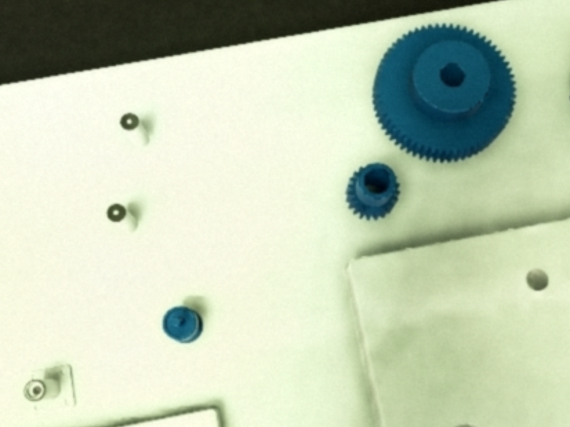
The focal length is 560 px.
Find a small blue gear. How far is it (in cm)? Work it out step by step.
Location: (373, 201)
Endpoints: (346, 191), (398, 191)
Apparent size = 398 - 346 = 52 px
Real size: about 2.2 cm
Depth = focal length * real size / apparent size = 560 * 2.2 / 52 = 23.7 cm
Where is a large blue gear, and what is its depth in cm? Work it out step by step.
Location: (445, 91)
Endpoints: (400, 149), (485, 36)
Apparent size = sqrt((485 - 400)^2 + (149 - 36)^2) = 141 px
Real size: about 6.4 cm
Depth = focal length * real size / apparent size = 560 * 6.4 / 141 = 25.4 cm
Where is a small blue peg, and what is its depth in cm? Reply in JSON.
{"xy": [191, 324], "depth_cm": 22.4}
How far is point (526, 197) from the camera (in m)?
0.249
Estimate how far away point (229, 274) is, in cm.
24.2
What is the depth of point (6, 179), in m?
0.247
